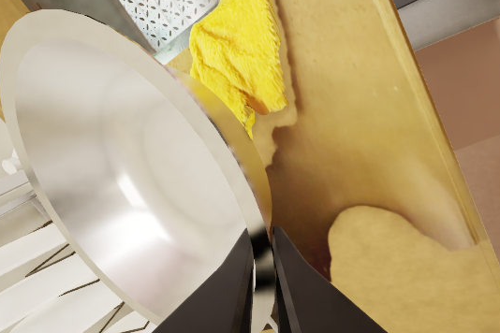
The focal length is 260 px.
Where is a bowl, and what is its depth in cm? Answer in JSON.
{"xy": [139, 166], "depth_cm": 18.9}
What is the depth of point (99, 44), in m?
0.086
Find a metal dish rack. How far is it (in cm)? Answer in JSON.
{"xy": [11, 185], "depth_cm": 20.8}
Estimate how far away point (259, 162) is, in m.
0.118
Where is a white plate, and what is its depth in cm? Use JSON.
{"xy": [24, 244], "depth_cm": 24.1}
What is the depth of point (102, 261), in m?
0.177
